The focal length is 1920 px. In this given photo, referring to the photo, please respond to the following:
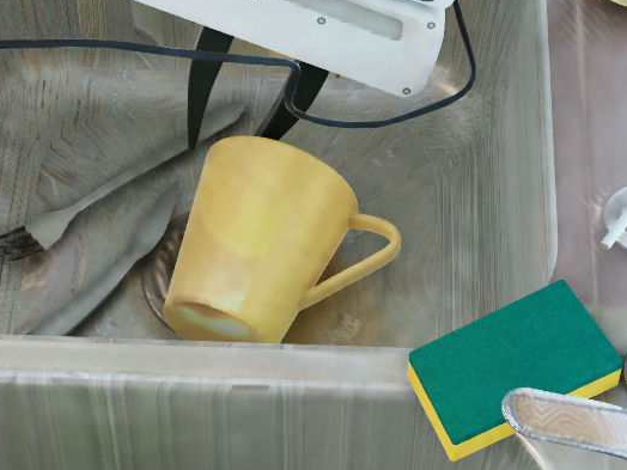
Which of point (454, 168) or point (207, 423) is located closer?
point (207, 423)

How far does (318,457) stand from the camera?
1075mm

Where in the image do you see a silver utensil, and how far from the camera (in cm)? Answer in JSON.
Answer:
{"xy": [44, 225], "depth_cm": 130.8}

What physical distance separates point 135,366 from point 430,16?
297 mm

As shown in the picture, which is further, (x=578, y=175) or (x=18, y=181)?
(x=18, y=181)

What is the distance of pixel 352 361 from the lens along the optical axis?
1.035 meters

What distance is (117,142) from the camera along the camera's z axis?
1.363m

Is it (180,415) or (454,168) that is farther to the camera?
(454,168)

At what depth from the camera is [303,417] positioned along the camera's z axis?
1.045 meters

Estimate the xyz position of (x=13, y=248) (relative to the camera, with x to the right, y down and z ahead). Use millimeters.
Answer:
(-204, 9, 1306)

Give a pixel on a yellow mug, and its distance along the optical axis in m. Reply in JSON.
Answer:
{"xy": [257, 258], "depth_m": 1.205}

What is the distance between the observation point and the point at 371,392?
102.6cm

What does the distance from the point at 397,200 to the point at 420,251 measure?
0.047 m

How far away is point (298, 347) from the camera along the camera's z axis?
104.0 cm

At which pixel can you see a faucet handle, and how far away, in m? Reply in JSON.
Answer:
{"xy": [578, 422], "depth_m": 0.873}

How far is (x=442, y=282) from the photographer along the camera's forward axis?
4.237ft

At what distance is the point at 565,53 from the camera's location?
1.167 metres

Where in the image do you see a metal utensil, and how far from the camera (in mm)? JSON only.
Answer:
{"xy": [83, 303], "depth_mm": 1273}

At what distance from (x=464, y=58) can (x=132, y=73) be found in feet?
0.786

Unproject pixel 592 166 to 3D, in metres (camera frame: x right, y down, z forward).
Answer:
(0.162, -0.040, 1.114)

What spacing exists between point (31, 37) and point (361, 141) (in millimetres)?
246
